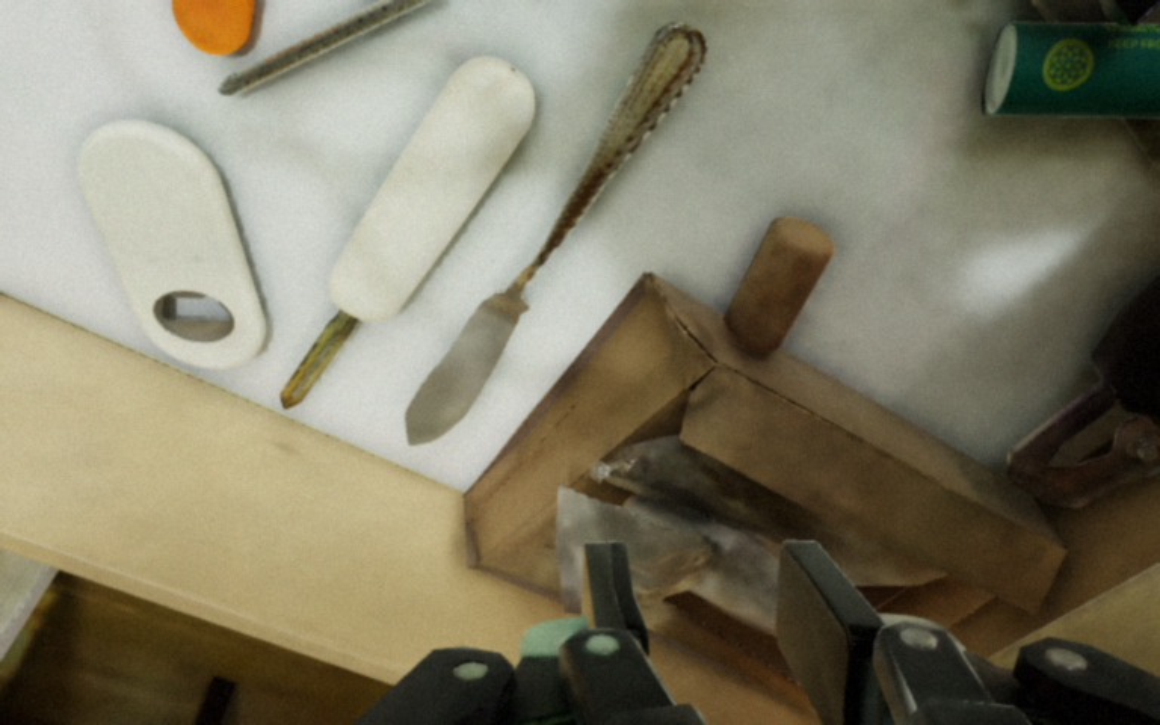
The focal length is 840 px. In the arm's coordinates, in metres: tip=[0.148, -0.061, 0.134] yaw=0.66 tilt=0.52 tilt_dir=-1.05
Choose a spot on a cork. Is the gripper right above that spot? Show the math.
Cork: at (757, 325)
Spot straight below the gripper: (660, 193)
Error right in the image ≈ 0.037 m
Error up in the image ≈ -0.037 m
Image right, in the arm's axes = (cos(yaw), sin(yaw)) = (cos(0.66), sin(0.66)) = (0.790, 0.613)
Image up, in the arm's axes = (-sin(yaw), cos(yaw)) = (-0.613, 0.790)
Move = error right · image right + error up · image up = 0.037 · (0.790, 0.613) + (-0.037) · (-0.613, 0.790) = (0.052, -0.007) m
Target = tip + move = (0.148, -0.061) + (0.052, -0.007) = (0.200, -0.068) m
Length of the move = √(0.052² + (-0.007)²) = 0.052 m
Lined up (within 0.02 m)? 0.052 ≥ 0.02, so no
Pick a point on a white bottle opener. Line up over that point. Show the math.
White bottle opener: at (160, 177)
Spot straight below the gripper: (660, 193)
Error right in the image ≈ -0.170 m
Error up in the image ≈ 0.000 m
Image right, in the arm's axes = (cos(yaw), sin(yaw)) = (cos(0.66), sin(0.66)) = (0.790, 0.613)
Image up, in the arm's axes = (-sin(yaw), cos(yaw)) = (-0.613, 0.790)
Move = error right · image right + error up · image up = -0.170 · (0.790, 0.613) + 0.000 · (-0.613, 0.790) = (-0.134, -0.104) m
Target = tip + move = (0.148, -0.061) + (-0.134, -0.104) = (0.014, -0.165) m
Length of the move = √((-0.134)² + (-0.104)²) = 0.170 m
Lined up to begin with (within 0.02 m)? 0.170 ≥ 0.02, so no
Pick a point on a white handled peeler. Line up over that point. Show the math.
White handled peeler: at (475, 153)
Spot straight below the gripper: (660, 193)
Error right in the image ≈ -0.061 m
Error up in the image ≈ 0.019 m
Image right, in the arm's axes = (cos(yaw), sin(yaw)) = (cos(0.66), sin(0.66)) = (0.790, 0.613)
Image up, in the arm's axes = (-sin(yaw), cos(yaw)) = (-0.613, 0.790)
Move = error right · image right + error up · image up = -0.061 · (0.790, 0.613) + 0.019 · (-0.613, 0.790) = (-0.060, -0.022) m
Target = tip + move = (0.148, -0.061) + (-0.060, -0.022) = (0.088, -0.083) m
Length of the move = √((-0.060)² + (-0.022)²) = 0.064 m
Lined up to begin with (within 0.02 m)? 0.064 ≥ 0.02, so no
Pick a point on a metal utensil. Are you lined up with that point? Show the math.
Metal utensil: at (668, 62)
Spot straight below the gripper: (660, 193)
Error right in the image ≈ -0.002 m
Error up in the image ≈ 0.046 m
Image right, in the arm's axes = (cos(yaw), sin(yaw)) = (cos(0.66), sin(0.66)) = (0.790, 0.613)
Image up, in the arm's axes = (-sin(yaw), cos(yaw)) = (-0.613, 0.790)
Move = error right · image right + error up · image up = -0.002 · (0.790, 0.613) + 0.046 · (-0.613, 0.790) = (-0.030, 0.035) m
Target = tip + move = (0.148, -0.061) + (-0.030, 0.035) = (0.118, -0.026) m
Length of the move = √((-0.030)² + 0.035²) = 0.046 m
Lined up (within 0.02 m)? 0.046 ≥ 0.02, so no
